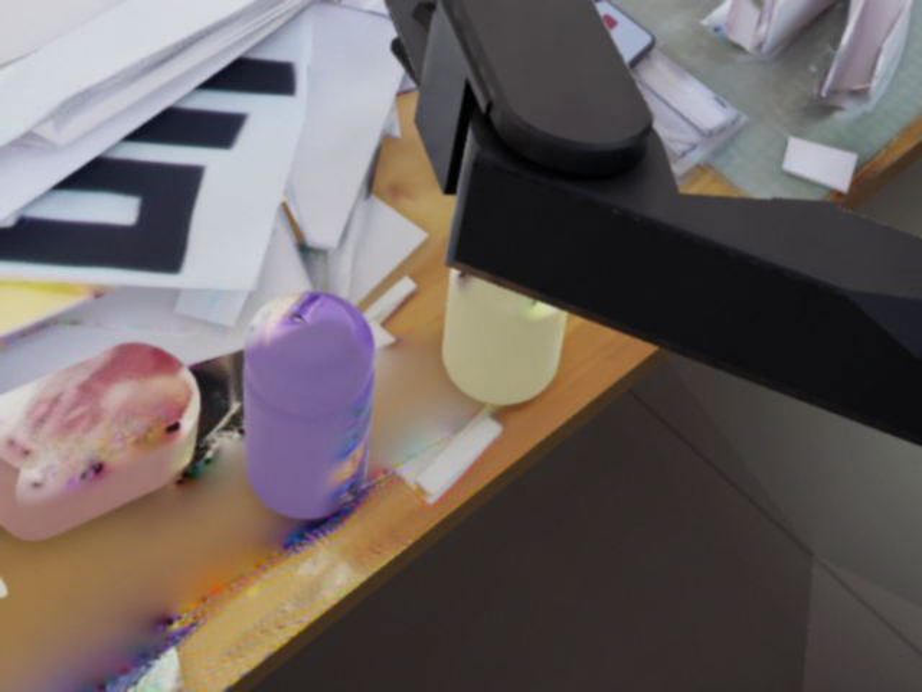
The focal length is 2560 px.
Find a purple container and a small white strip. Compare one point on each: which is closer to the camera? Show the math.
Purple container: pixel (310, 368), depth: about 145.6 cm
Small white strip: pixel (455, 454), depth: about 160.9 cm
Compare the depths: 145.6 < 160.9
Answer: purple container
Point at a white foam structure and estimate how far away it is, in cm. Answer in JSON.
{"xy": [882, 18], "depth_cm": 182.8}
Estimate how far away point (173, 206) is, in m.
1.655
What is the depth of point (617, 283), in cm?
127.2
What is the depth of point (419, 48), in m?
1.441
